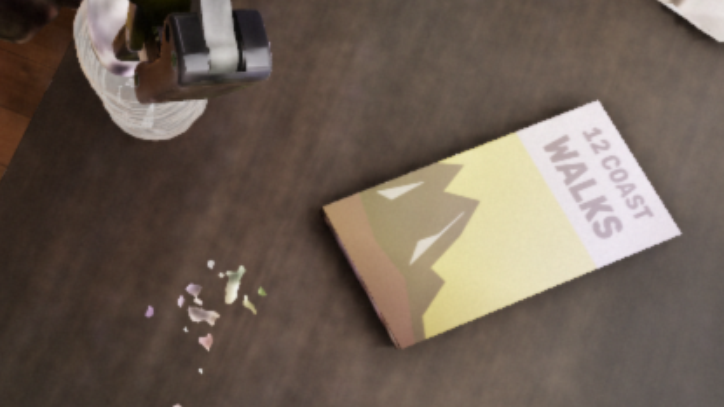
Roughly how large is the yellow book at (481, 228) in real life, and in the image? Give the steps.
Actual size ≈ 17.6 cm
Edge pixels: (357, 279), (638, 164)
Size in the image = √((638 - 357)² + (279 - 164)²) = 304 px
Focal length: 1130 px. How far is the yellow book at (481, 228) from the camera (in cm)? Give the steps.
Depth = focal length × actual size / size in the image = 1130 × 17.6 / 304 = 65.4 cm
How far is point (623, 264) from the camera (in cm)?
65.9
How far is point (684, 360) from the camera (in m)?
0.65
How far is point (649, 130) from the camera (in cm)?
68.0
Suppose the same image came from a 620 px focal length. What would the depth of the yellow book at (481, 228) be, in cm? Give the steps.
Depth = focal length × actual size / size in the image = 620 × 17.6 / 304 = 35.9 cm
